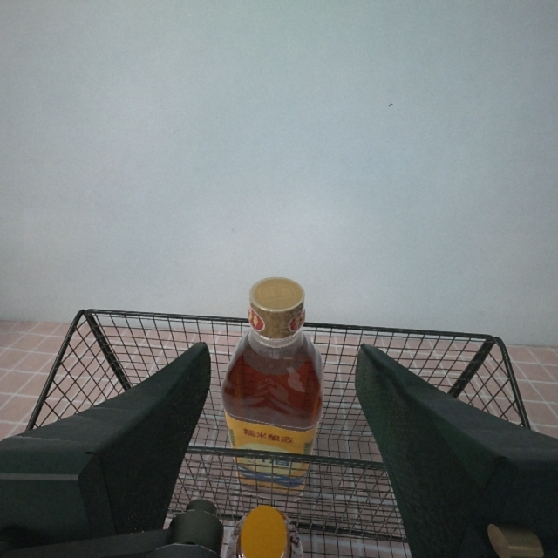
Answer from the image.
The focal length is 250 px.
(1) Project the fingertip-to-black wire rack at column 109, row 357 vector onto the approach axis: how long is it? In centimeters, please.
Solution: The axial distance from the jaws to the black wire rack at column 109, row 357 is 12.4 centimeters.
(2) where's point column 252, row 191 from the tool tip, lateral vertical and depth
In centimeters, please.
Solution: The TCP reaches point column 252, row 191 after a tool-frame translation of 3.8 centimeters left, 8.6 centimeters up and 28.1 centimeters forward.
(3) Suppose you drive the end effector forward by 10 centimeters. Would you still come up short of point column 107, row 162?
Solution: yes
